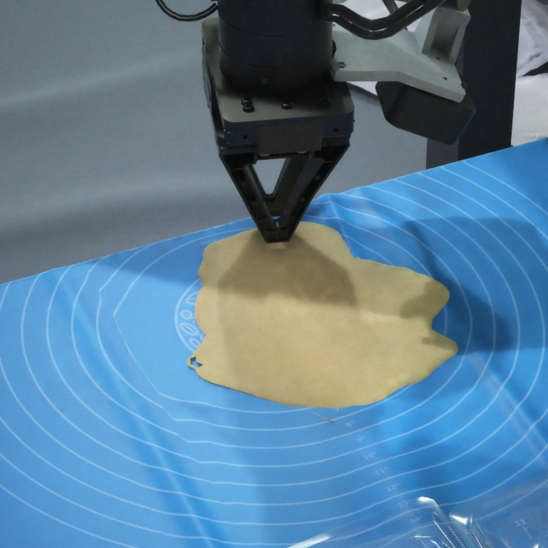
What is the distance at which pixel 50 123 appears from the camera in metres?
1.528

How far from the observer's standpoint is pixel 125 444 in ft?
3.043

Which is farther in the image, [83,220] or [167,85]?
[167,85]

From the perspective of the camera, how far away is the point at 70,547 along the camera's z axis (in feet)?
2.864

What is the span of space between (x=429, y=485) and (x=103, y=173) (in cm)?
64.4

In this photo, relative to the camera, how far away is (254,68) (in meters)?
0.967

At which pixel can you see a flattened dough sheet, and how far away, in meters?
(267, 334), 0.990 meters

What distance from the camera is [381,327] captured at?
993mm

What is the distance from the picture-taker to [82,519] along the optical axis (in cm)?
88.7

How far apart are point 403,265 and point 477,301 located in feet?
0.157

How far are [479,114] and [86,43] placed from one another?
0.432m

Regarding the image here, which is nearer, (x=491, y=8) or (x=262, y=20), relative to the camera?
(x=262, y=20)

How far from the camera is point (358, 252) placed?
1046mm

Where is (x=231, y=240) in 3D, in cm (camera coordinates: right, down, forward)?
(-2.3, -1.8, 105.4)

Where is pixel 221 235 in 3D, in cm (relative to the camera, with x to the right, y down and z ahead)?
(-2.8, -2.1, 106.1)

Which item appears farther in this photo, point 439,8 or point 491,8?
point 491,8

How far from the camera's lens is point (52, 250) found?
1.409 meters

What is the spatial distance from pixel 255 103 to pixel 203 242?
0.116 meters
